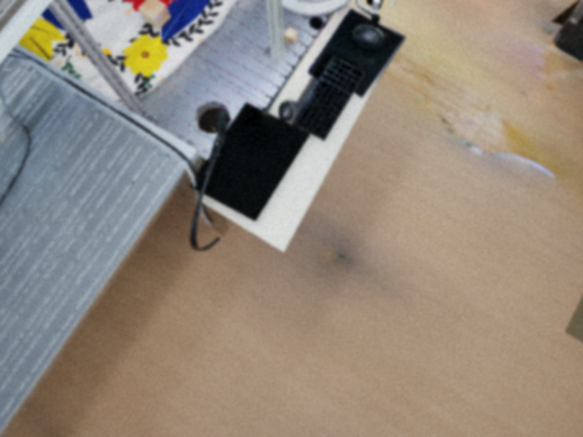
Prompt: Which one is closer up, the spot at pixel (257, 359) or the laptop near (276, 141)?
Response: the laptop near (276, 141)

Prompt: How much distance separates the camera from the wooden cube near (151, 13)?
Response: 1.56 m

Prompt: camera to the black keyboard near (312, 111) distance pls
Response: 1.50 m

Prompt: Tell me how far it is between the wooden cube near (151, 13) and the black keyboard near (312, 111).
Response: 0.57 m

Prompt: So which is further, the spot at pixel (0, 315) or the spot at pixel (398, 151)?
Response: the spot at pixel (398, 151)

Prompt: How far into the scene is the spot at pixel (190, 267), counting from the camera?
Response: 2.20 m

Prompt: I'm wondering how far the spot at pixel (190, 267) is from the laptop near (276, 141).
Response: 0.91 m

